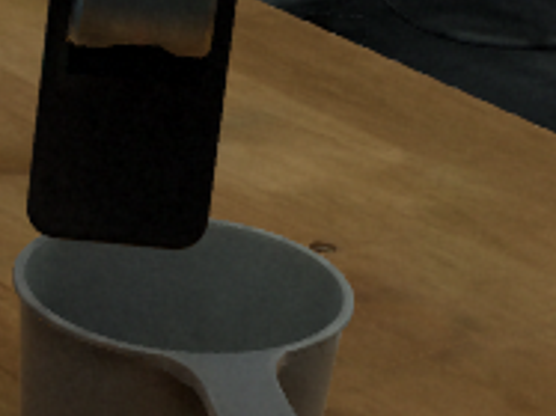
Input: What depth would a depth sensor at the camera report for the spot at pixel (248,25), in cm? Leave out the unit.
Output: 103.5
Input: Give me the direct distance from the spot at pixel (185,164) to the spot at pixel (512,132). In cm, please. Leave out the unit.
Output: 65.0
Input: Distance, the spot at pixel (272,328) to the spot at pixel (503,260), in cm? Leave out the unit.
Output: 16.7
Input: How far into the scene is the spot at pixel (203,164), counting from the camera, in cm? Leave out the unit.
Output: 31.3
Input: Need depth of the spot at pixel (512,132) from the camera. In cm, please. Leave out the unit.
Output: 95.5
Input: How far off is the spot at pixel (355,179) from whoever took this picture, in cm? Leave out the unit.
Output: 89.4
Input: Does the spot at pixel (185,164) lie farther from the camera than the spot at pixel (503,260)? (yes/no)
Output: no
